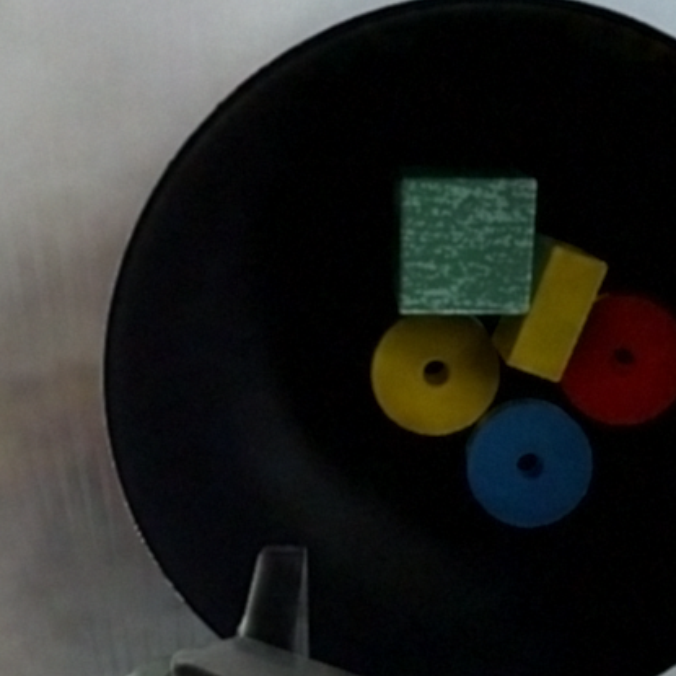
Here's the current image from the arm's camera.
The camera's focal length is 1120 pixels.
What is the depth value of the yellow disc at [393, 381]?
about 305 mm
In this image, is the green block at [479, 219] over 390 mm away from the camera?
no
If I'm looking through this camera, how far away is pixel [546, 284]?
about 286 mm
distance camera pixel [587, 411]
about 305 mm
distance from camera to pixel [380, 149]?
about 303 mm
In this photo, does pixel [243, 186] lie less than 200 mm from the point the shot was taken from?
no
